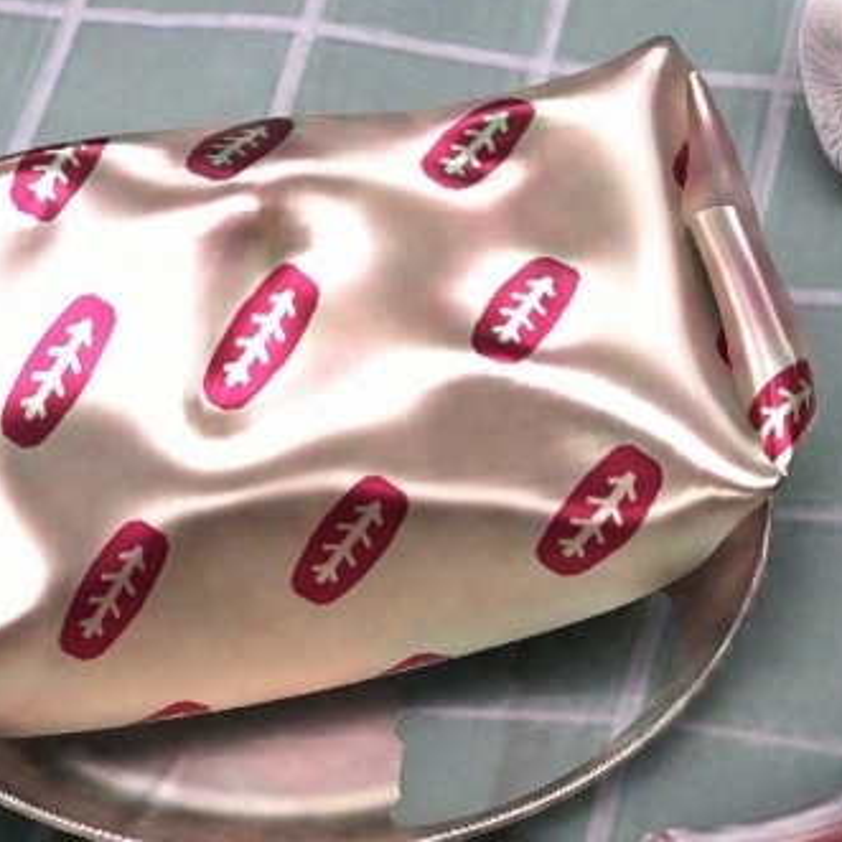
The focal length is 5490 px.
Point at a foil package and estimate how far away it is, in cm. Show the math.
Location: (36, 515)
Edge pixels: (219, 124), (320, 688)
Size in the image = √((320 - 219)² + (688 - 124)²) = 573 px
Physical size ≈ 8.0 cm
Depth = focal length · physical size / size in the image = 5490 · 8.0 / 573 = 76.6 cm
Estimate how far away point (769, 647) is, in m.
0.773
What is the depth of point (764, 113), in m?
0.863
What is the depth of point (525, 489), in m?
0.748
